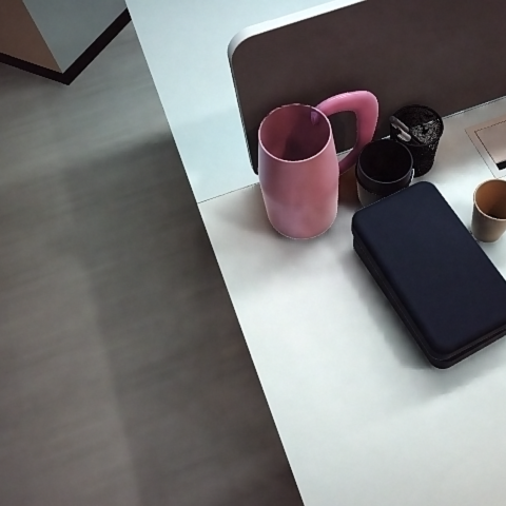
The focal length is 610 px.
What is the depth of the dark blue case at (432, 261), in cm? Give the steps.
True size: about 26.2 cm
Edge pixels: (390, 195), (482, 340)
Apparent size = sqrt((482 - 390)^2 + (340 - 195)^2) = 172 px
Distance from the camera = focal length * true size / apparent size = 610 * 26.2 / 172 = 92.9 cm
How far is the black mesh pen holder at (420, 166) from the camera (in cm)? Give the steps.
True size: about 10.3 cm
Edge pixels: (403, 107), (434, 159)
Apparent size = sqrt((434 - 403)^2 + (159 - 107)^2) = 61 px
Distance from the camera = focal length * true size / apparent size = 610 * 10.3 / 61 = 103.0 cm
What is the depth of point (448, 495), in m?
0.841
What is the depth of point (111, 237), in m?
1.922
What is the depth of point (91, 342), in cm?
176.7
